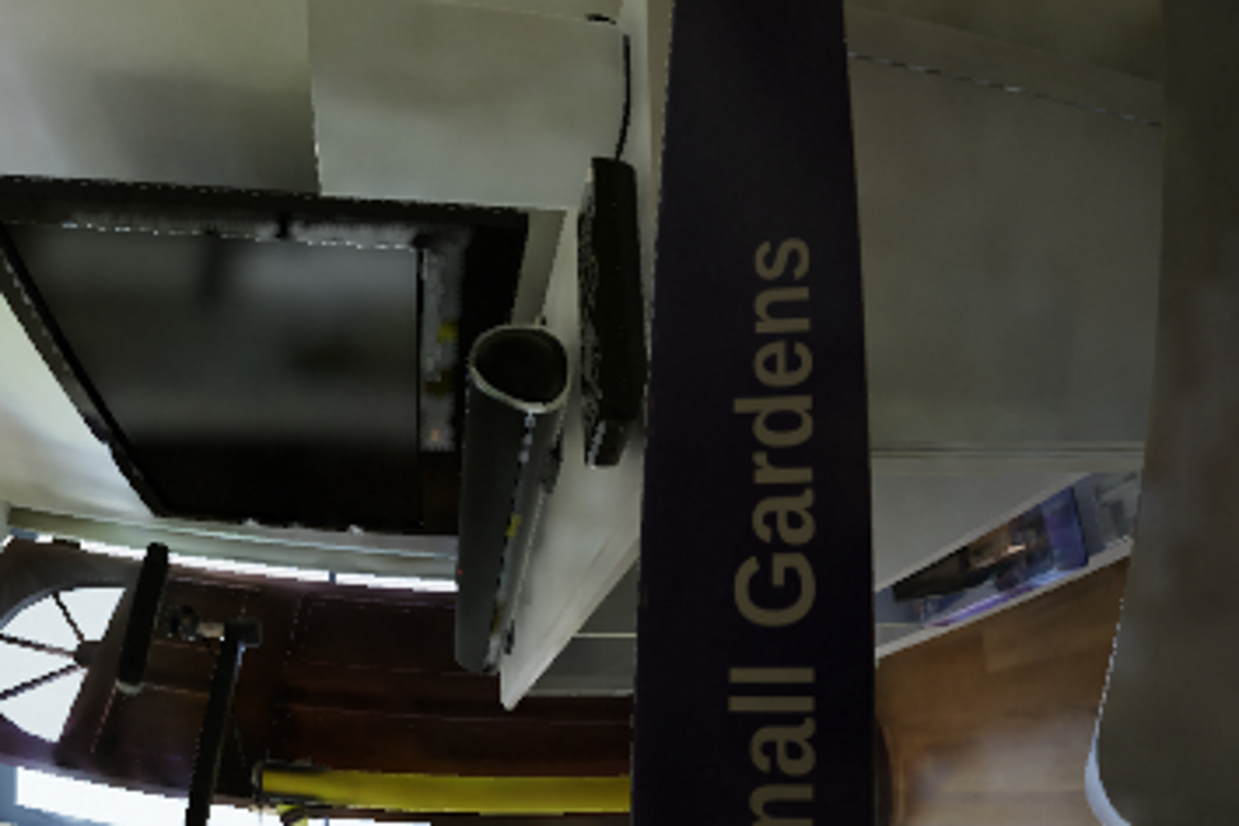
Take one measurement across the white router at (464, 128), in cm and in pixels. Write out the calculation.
Actual size ≈ 12.3 cm
Edge pixels: (460, 202), (472, 4)
Size in pixels = √((472 − 460)² + (202 − 4)²) = 198 px
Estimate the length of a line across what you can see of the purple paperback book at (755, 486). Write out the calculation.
Actual size ≈ 2.6 cm
Edge pixels: (641, 486), (871, 486)
Size in pixels = 871 − 641 = 230 px
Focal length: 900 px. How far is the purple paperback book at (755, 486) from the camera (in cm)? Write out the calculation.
Distance from the camera = focal length × actual size / size in pixels = 900 × 2.6 / 230 = 10.2 cm
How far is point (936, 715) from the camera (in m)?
1.257
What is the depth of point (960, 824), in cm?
114.0
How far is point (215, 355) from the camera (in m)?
0.824
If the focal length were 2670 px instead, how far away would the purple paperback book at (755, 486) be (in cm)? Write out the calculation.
Distance from the camera = focal length × actual size / size in pixels = 2670 × 2.6 / 230 = 30.2 cm
